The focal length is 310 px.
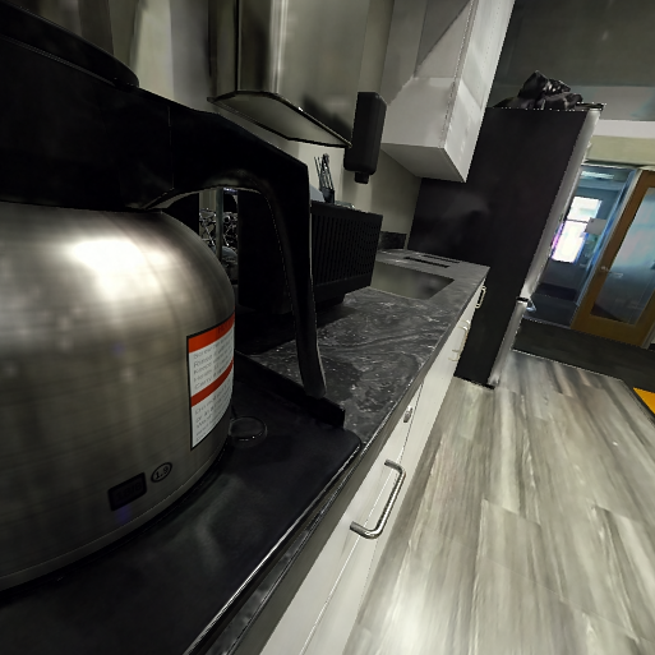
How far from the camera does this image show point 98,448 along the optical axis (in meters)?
0.106

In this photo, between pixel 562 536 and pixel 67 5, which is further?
pixel 562 536

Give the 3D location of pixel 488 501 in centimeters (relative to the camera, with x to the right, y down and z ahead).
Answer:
(67.2, 72.2, 114.8)

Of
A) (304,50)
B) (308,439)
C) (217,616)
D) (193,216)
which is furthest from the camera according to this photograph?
(304,50)

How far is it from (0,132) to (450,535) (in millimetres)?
1314

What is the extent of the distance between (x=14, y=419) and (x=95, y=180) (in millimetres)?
76

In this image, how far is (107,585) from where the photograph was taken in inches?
4.41

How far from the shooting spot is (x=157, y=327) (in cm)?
11.0

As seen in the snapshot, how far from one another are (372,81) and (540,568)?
1864 mm

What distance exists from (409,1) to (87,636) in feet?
5.674

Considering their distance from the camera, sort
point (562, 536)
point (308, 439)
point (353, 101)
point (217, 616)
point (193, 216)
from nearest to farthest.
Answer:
point (217, 616) → point (308, 439) → point (193, 216) → point (353, 101) → point (562, 536)

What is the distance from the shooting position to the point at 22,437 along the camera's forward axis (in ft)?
0.302

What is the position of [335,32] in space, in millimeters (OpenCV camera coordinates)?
(27, -617, 687)

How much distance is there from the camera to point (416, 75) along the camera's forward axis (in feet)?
3.985

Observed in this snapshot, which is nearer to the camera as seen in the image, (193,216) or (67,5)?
(67,5)

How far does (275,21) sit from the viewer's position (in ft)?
1.861

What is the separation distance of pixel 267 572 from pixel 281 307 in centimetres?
22.6

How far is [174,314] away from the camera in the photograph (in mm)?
116

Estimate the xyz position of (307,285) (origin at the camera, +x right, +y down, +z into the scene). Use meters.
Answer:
(-0.007, -0.018, 0.145)

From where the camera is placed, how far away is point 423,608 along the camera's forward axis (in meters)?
0.788

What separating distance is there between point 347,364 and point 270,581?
217 mm

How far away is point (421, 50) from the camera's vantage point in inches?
46.79

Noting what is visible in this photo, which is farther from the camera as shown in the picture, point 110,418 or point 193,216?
point 193,216
